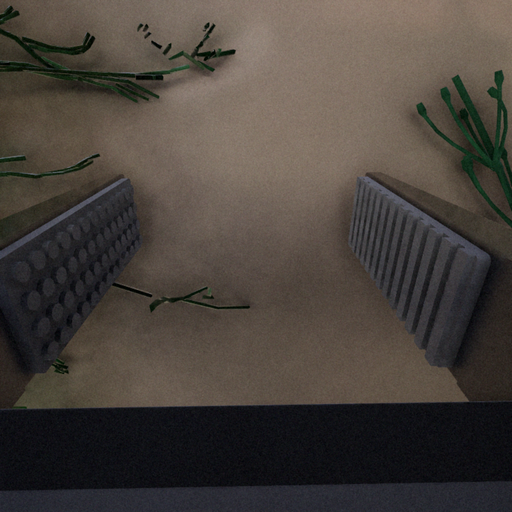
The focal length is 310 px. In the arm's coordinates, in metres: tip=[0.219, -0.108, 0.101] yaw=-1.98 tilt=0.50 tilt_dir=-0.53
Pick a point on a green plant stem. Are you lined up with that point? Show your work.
Green plant stem: pixel (492, 159)
Where the gripper would land: (244, 213)
Gap right in the picture: about 0.087 m
Gap up in the picture: about 0.017 m
Picture right, in the arm's axes = (cos(yaw), sin(yaw)) = (cos(-1.98), sin(-1.98)) = (-0.398, -0.917)
Picture up, in the arm's axes = (-sin(yaw), cos(yaw)) = (0.917, -0.398)
Move = gap right * picture right + gap up * picture up = 0.087 * (-0.398, -0.917) + 0.017 * (0.917, -0.398) = (-0.019, -0.087) m
Target = tip + move = (0.219, -0.108) + (-0.019, -0.087) = (0.200, -0.195) m
Length of the move = sqrt((-0.019)^2 + (-0.087)^2) = 0.089 m
Lined up (within 0.02 m)? 0.089 >= 0.02, so no
